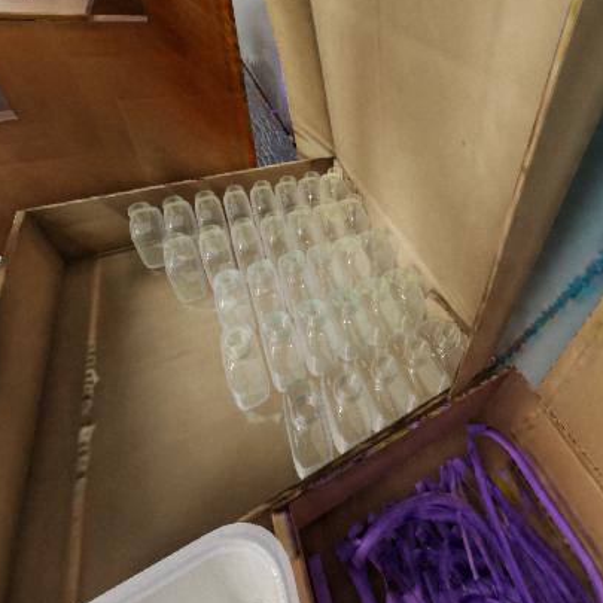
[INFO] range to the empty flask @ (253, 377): 18.9 cm
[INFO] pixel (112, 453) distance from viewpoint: 21.7 cm
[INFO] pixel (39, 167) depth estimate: 24.4 cm
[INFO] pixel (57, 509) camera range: 20.8 cm
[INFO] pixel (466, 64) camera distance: 7.7 cm
